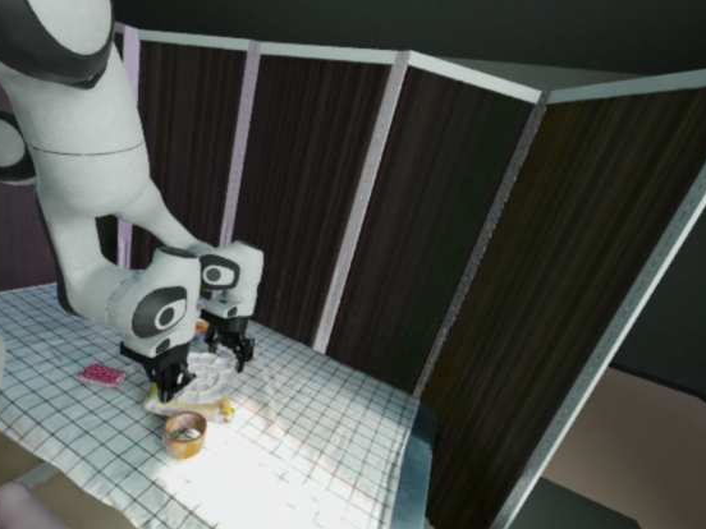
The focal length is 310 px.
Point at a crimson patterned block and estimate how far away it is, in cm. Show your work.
Location: (106, 375)
Edge pixels: (83, 370), (120, 379)
Apparent size = √((120 − 83)² + (379 − 370)²) = 38 px
Real size ≈ 9.6 cm
Depth = focal length × real size / apparent size = 310 × 9.6 / 38 = 78.3 cm
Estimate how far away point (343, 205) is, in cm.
113.1
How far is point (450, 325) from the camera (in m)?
1.241
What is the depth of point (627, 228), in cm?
79.2
